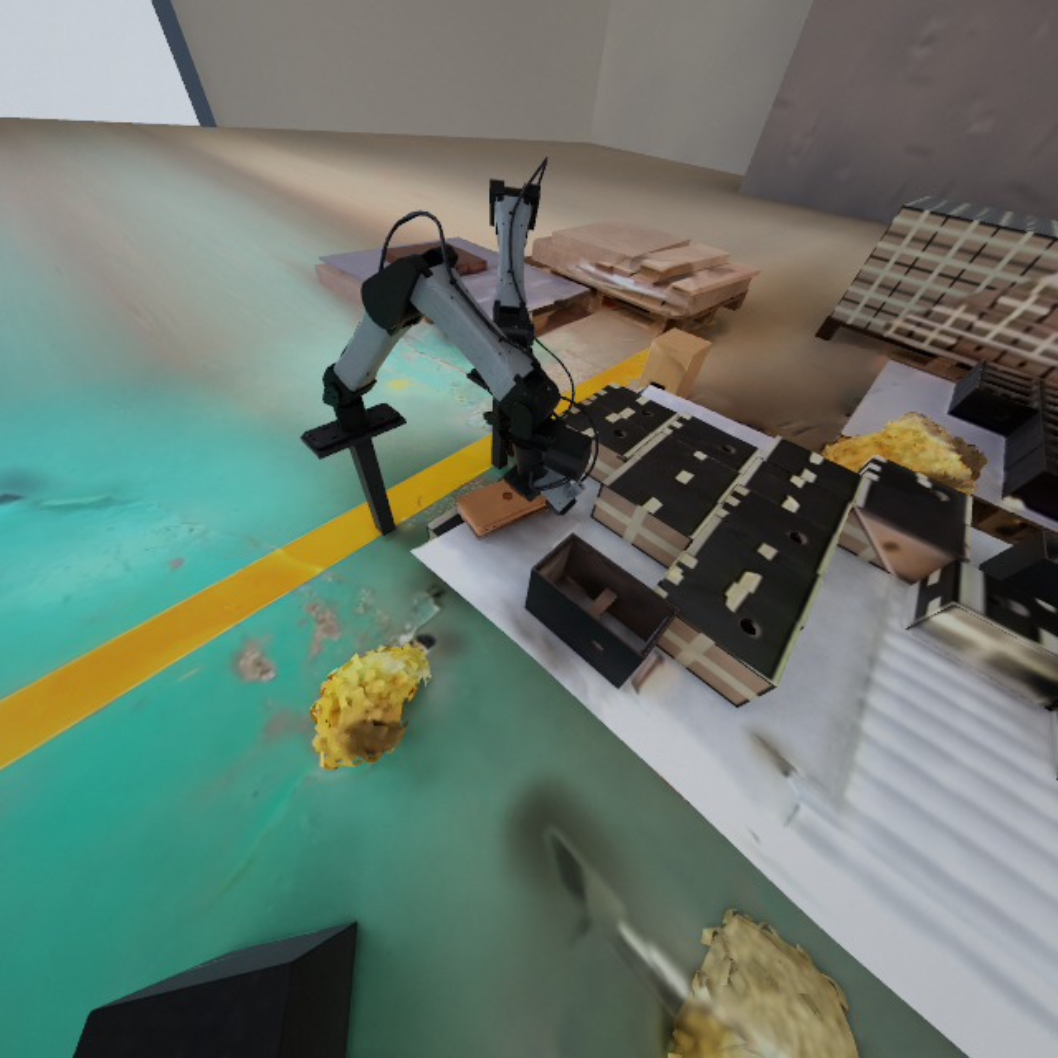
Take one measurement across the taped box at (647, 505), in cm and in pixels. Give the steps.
Actual size ~ 21.5 cm
Endpoints: (606, 477), (695, 538)
Size in the image = sqrt((695 - 606)**2 + (538 - 477)**2) = 108 px
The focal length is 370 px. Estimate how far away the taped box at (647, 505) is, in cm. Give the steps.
Depth = focal length * actual size / size in the image = 370 * 21.5 / 108 = 73.7 cm
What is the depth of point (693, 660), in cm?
63.3
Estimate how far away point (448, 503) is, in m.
1.204
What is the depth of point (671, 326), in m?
2.128
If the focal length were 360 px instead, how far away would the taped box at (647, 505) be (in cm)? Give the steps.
Depth = focal length * actual size / size in the image = 360 * 21.5 / 108 = 71.7 cm
